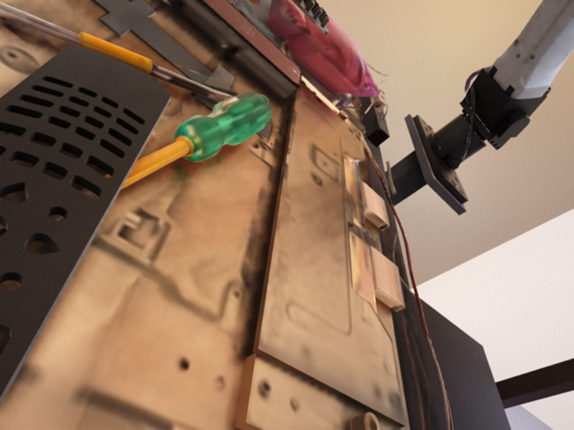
In this image, the green-handled screwdriver at 254,108 is behind the metal plate at 299,284 by roughly 1.4 inches.
The range from the camera to the reddish-brown electronic module at 234,18 is 12.3 inches.
In camera coordinates, the yellow-sleeved screwdriver shaft at 136,60 has a depth of 7.9 inches.
The surface at 292,358 is farther from the camera than the surface at 28,196 by 1.7 inches.
Of the surface at 13,128 and the surface at 491,136, the one in front from the camera's view is the surface at 13,128.
Relative to the camera, the surface at 356,339 sits at a depth of 7.7 inches.
